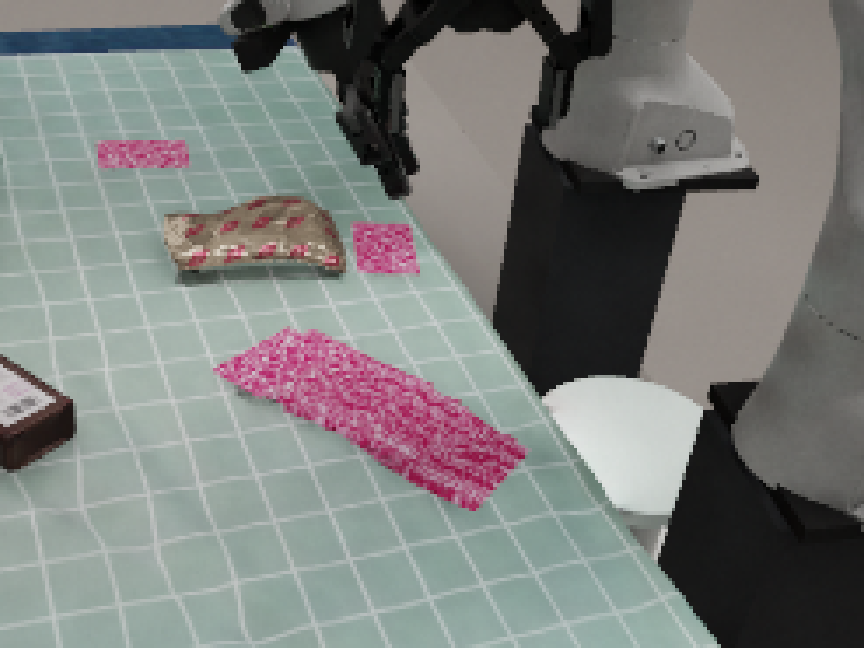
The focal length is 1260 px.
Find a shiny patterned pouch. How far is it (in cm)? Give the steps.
Pixel: (288, 239)
Opposite edges: (165, 234), (339, 234)
Apparent size = 339 - 165 = 174 px
Actual size ~ 15.0 cm
Distance from the camera = focal length * actual size / apparent size = 1260 * 15.0 / 174 = 108.6 cm
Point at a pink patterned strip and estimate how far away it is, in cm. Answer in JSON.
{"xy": [452, 443], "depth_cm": 94.7}
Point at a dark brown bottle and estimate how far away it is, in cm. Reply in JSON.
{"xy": [19, 436], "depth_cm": 85.1}
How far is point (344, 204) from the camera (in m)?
1.209
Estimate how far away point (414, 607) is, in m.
0.822
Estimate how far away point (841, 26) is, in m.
0.842
